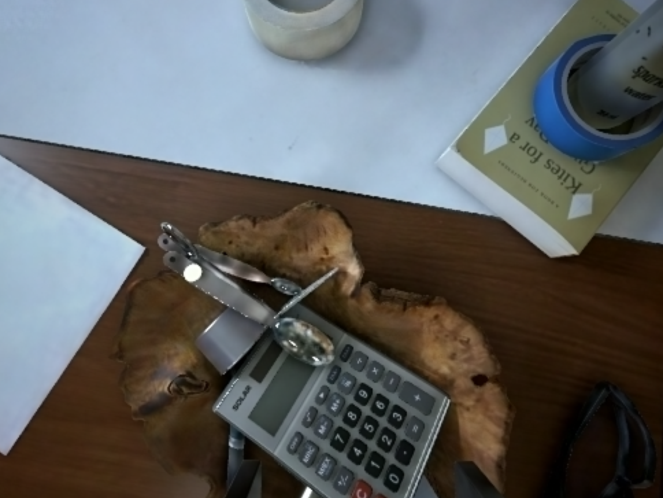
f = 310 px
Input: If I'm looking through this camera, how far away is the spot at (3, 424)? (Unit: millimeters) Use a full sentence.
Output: Seen from the camera, the spot at (3, 424) lies at a depth of 268 millimeters.
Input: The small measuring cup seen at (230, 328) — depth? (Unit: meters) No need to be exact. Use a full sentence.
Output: The distance from the camera to the small measuring cup seen at (230, 328) is 0.22 meters.
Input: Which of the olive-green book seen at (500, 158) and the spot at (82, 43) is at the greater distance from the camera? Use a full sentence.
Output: Measured from the camera, the farther of the olive-green book seen at (500, 158) and the spot at (82, 43) is the spot at (82, 43).
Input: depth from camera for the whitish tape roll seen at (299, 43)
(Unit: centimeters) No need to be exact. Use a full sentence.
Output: The distance from the camera to the whitish tape roll seen at (299, 43) is 28 centimeters.
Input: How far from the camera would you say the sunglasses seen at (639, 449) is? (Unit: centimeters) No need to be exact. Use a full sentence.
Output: The z-distance from the camera to the sunglasses seen at (639, 449) is 25 centimeters.
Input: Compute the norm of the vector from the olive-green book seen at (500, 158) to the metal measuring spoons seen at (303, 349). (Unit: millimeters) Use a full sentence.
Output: A straight line from the olive-green book seen at (500, 158) to the metal measuring spoons seen at (303, 349) would be 224 millimeters long.
